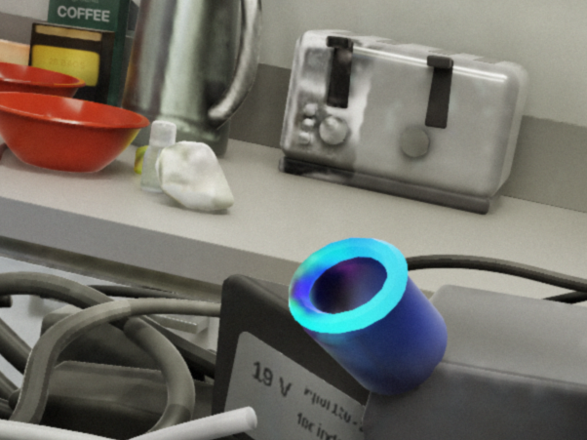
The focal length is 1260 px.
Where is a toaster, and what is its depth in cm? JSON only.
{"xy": [359, 132], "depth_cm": 145.2}
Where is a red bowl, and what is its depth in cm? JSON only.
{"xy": [18, 121], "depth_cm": 120.8}
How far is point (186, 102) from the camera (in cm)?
145.8
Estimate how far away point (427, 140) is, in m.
1.43
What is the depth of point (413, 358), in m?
0.33
